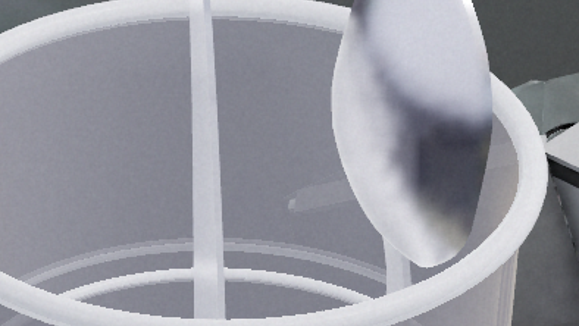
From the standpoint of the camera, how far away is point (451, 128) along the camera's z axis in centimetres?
50.7

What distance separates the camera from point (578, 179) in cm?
61.1

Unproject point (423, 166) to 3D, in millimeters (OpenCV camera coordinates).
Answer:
(15, 0, 512)

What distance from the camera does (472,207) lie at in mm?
513

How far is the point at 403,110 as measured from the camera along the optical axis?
1.675ft

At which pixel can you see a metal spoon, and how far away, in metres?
(413, 84), 0.508 metres

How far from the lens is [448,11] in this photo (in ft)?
1.656

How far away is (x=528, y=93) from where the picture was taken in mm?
632

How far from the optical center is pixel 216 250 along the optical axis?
0.595 metres

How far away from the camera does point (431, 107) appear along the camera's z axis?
1.665 ft

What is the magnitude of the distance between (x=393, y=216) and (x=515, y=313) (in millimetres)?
110

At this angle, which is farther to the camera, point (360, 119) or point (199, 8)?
point (199, 8)

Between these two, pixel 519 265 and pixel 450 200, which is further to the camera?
pixel 519 265

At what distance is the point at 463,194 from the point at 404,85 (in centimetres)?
1.4

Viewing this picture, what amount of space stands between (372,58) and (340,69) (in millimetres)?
11

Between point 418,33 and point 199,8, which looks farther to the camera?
point 199,8

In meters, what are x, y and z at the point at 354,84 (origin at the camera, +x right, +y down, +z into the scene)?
(0.008, -0.009, 0.518)
